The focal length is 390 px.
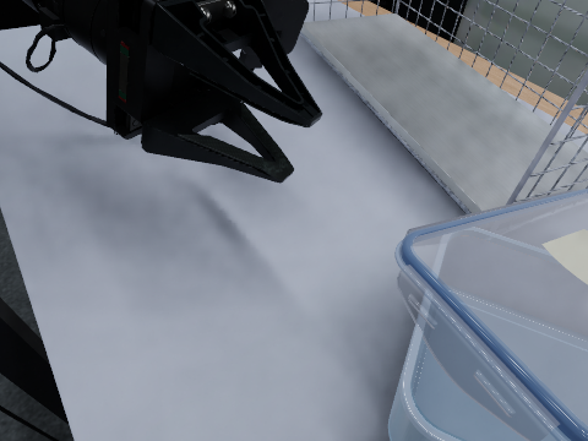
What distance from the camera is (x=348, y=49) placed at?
1.554ft

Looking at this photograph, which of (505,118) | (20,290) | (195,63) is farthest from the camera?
(20,290)

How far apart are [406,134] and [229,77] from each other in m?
0.224

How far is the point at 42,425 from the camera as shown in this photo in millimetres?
793

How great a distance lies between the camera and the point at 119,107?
8.95 inches

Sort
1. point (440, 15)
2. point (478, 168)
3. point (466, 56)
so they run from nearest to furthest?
1. point (478, 168)
2. point (466, 56)
3. point (440, 15)

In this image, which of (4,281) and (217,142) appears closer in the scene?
(217,142)

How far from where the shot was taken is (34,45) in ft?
0.665

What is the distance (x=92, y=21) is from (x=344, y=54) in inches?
12.71

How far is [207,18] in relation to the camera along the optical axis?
185 mm

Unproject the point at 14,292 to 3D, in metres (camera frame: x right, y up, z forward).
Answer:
(-0.664, -0.171, 0.994)

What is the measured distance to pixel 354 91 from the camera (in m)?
0.430

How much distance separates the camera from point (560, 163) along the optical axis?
0.334m

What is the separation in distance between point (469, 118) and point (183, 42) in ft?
0.994

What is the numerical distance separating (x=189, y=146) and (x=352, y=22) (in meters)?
0.412

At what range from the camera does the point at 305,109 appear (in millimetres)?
195

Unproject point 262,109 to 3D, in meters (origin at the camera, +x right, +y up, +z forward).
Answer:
(-0.015, 0.054, 0.192)

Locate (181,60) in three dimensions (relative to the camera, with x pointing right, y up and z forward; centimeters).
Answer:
(-5.0, 7.2, 18.2)

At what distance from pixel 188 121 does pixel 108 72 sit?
4.4cm

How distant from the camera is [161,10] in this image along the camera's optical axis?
0.167 metres

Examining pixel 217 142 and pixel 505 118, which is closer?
pixel 217 142

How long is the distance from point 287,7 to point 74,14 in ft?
0.389

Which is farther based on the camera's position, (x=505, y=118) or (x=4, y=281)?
(x=4, y=281)
